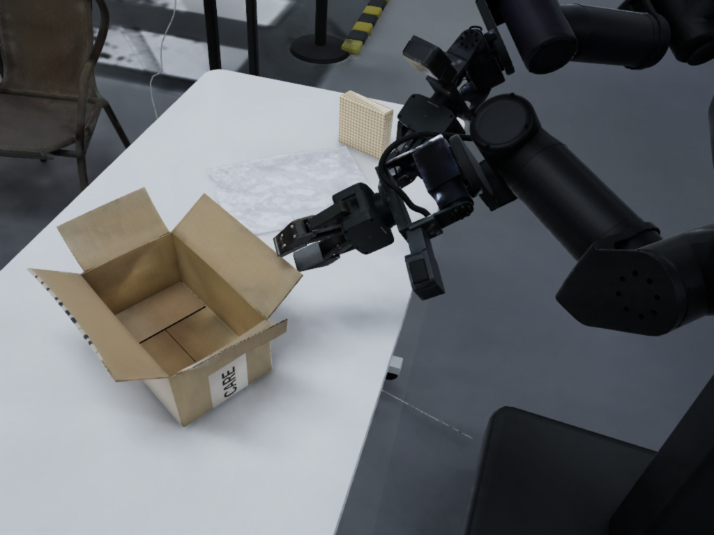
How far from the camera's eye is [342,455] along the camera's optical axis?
77.3cm

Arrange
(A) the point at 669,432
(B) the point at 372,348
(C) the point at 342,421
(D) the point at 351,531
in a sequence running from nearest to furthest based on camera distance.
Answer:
(C) the point at 342,421, (B) the point at 372,348, (D) the point at 351,531, (A) the point at 669,432

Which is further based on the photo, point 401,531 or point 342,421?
point 401,531

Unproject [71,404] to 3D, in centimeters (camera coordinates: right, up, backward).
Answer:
(-35.6, -17.1, -80.2)

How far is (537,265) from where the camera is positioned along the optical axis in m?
2.249

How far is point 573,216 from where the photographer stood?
0.650 m

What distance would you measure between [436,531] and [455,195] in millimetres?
1072

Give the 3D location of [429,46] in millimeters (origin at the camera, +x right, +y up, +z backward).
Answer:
(89, 273, -792)

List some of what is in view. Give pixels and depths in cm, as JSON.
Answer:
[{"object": "brown cardboard box", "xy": [137, 270], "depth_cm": 89.2}, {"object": "beige checkered block", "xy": [367, 116], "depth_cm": 119.4}]

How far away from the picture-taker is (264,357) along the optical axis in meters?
0.829

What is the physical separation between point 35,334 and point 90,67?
1187 mm

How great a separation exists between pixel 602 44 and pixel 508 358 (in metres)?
1.205

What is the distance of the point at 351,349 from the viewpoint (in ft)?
2.932

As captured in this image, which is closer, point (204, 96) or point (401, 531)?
point (204, 96)

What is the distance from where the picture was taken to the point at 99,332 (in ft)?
2.354

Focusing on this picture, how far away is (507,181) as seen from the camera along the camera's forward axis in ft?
2.369

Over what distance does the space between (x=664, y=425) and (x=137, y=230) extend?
61.55 inches

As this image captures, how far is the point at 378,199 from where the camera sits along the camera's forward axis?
769 millimetres
